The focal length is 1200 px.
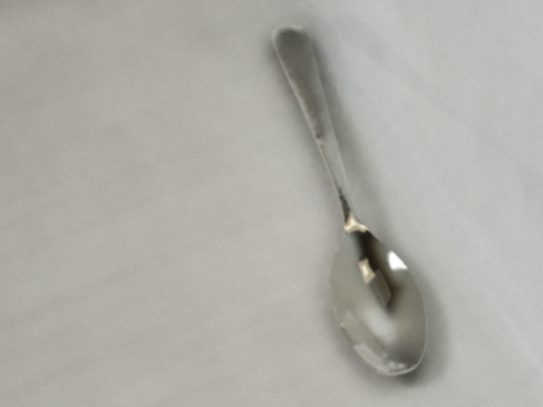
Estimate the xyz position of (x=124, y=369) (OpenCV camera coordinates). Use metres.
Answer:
(-0.048, 0.054, 0.402)

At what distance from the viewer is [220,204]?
17.47 inches

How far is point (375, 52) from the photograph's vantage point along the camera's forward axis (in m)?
0.45

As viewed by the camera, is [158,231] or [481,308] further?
[158,231]

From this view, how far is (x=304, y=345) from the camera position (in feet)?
1.31

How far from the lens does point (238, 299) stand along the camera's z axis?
16.34 inches

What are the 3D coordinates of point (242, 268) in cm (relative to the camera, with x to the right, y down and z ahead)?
(-1.0, 2.3, 42.4)

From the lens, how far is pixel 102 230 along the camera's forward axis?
442 mm

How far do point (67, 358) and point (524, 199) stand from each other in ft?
0.52

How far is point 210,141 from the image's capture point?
46.5 cm

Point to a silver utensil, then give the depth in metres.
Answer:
[365,311], 0.402 metres

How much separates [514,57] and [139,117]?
17.5 cm

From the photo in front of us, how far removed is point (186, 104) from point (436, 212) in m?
0.12

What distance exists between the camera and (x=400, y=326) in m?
0.40

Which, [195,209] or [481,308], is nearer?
[481,308]

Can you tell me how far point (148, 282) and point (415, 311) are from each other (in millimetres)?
94

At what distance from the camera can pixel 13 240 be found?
1.455ft
